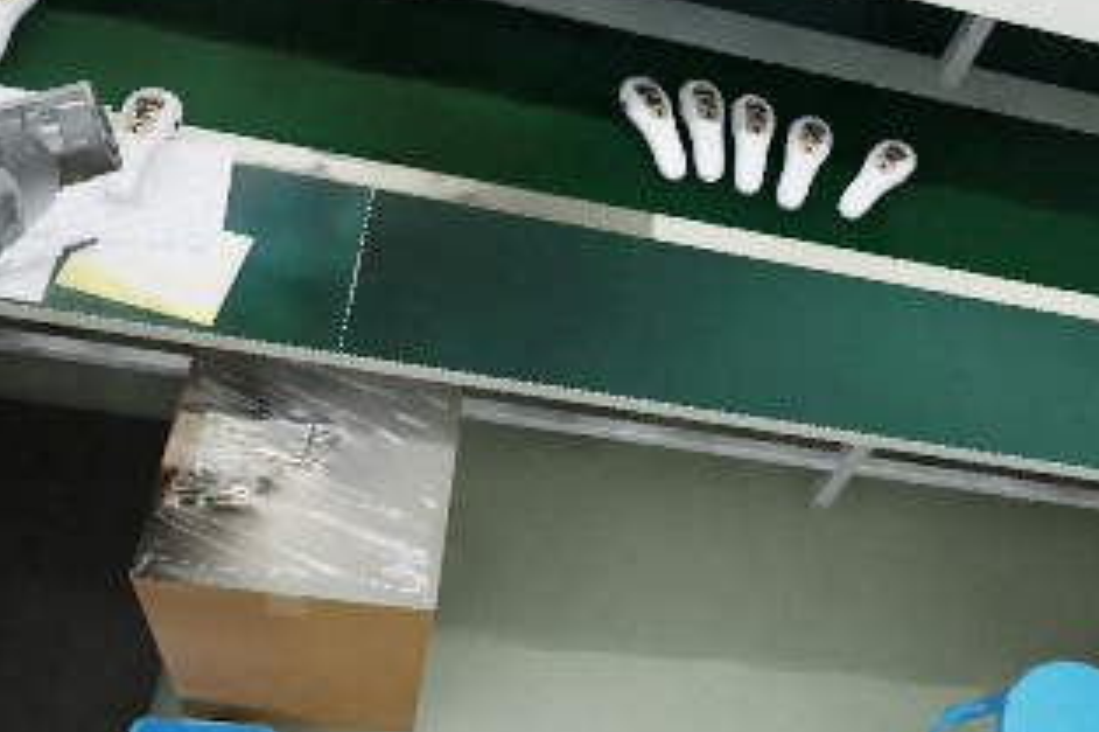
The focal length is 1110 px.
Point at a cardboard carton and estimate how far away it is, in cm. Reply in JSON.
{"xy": [246, 656], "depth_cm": 165.4}
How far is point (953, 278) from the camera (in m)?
1.82
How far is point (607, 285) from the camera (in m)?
1.63
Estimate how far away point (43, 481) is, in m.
2.04
